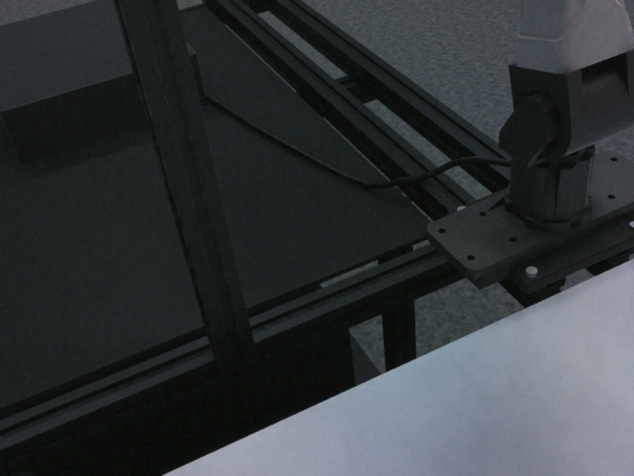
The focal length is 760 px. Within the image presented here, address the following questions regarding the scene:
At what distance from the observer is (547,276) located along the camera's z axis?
589 mm

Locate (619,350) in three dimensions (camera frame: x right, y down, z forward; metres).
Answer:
(0.219, 0.082, 0.548)

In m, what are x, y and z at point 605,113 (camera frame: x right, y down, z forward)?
(0.199, -0.086, 0.521)

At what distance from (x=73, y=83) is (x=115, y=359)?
0.39m

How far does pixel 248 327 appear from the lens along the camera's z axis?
58.1 centimetres

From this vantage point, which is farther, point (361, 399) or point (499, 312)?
point (499, 312)

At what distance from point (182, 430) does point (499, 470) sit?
482mm

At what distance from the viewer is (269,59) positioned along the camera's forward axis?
39.52 inches

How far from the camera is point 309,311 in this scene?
0.64 meters

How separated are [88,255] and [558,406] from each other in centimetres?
44.9

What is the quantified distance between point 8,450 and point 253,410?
0.38 m

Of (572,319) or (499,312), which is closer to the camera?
(572,319)

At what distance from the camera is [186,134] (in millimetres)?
473

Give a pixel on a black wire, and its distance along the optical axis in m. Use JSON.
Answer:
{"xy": [423, 177], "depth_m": 0.715}

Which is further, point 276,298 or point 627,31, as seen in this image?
point 276,298

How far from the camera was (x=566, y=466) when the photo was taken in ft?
1.57

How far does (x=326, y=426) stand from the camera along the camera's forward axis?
1.715 ft

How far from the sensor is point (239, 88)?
96.0cm
